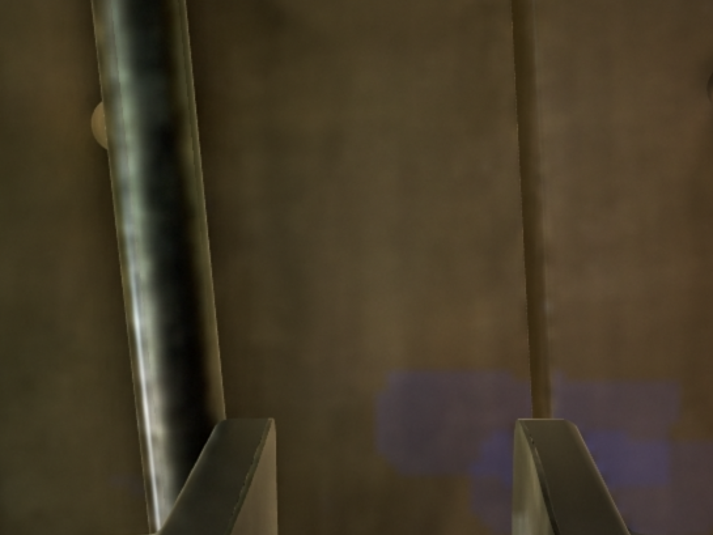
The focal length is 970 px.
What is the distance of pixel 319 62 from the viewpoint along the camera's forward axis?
16.6cm

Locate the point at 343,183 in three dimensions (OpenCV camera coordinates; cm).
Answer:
(-0.2, -1.5, 17.0)

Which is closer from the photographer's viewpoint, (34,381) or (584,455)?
(584,455)

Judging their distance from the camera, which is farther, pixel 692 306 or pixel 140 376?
pixel 692 306

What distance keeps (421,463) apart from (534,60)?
0.078 m

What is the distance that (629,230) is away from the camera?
0.193 meters

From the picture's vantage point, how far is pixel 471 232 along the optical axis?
181 mm

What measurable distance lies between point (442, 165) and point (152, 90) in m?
0.068

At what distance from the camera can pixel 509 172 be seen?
0.599 feet

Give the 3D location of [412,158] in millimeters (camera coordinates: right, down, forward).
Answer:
(10, -20, 175)

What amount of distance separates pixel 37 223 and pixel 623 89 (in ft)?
0.368

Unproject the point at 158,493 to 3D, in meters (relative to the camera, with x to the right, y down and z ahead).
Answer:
(-0.027, 0.031, 0.132)

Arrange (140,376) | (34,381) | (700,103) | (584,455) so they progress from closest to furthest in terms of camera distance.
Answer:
(584,455) → (140,376) → (34,381) → (700,103)

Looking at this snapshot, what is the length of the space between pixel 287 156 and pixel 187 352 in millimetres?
49

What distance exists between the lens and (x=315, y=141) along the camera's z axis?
0.168 m

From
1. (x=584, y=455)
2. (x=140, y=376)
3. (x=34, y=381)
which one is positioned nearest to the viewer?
(x=584, y=455)

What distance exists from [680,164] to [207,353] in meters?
0.113

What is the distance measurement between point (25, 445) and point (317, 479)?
0.050 m

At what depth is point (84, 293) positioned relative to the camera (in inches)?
6.11

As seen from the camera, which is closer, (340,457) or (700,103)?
(340,457)

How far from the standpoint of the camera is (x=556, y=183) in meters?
0.186

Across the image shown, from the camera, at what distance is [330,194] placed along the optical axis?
16.9 cm

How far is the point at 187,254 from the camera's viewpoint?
5.04 inches
